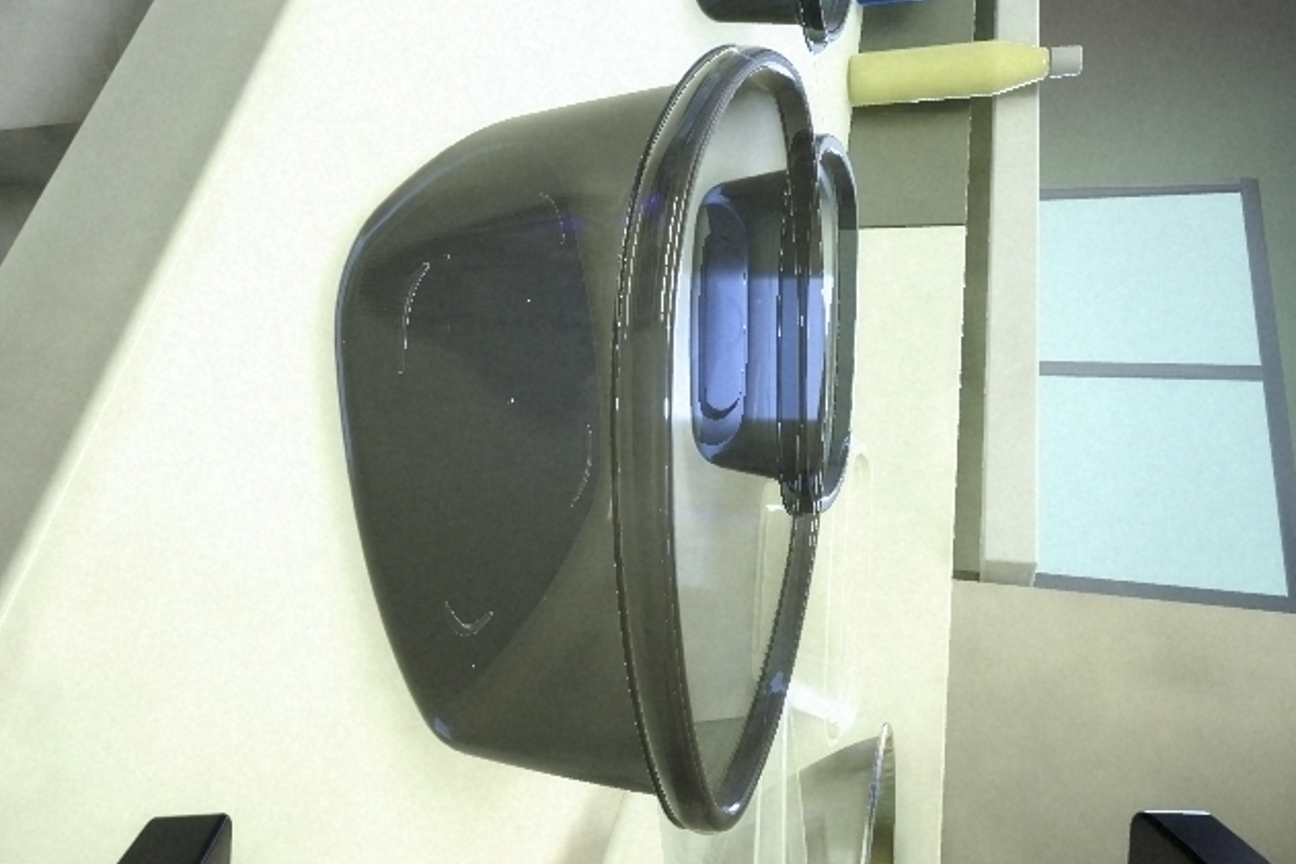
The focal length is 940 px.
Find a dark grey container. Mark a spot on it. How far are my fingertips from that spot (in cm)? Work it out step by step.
Where the fingertips would meet: pixel (662, 835), depth ≈ 10.5 cm
Dark grey container: pixel (547, 626), depth ≈ 16.7 cm
Forward = object depth - fingertip depth = 16.7 - 10.5 = 6.2 cm
Right of the fingertips ≈ -1.5 cm
Down from the fingertips ≈ -0.8 cm
Total distance = √(forward² + right² + down²) = √(6.2² + (-1.5)² + (-0.8)²) = 6.4 cm
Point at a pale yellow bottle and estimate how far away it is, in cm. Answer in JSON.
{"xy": [873, 83], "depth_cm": 88.2}
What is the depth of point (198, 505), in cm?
15.2
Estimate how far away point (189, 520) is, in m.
0.150
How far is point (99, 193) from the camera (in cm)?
15.9
